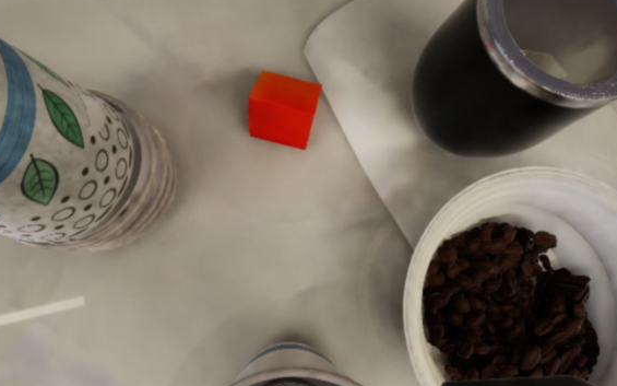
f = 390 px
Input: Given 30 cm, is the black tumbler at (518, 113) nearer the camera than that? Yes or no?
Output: yes
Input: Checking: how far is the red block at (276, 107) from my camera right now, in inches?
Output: 9.2 in
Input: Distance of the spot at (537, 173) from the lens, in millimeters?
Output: 214 mm
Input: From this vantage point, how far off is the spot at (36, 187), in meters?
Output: 0.139 m
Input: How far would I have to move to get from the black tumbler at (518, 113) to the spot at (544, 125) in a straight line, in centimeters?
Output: 1.6 cm
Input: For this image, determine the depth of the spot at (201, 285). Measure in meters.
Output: 0.250 m
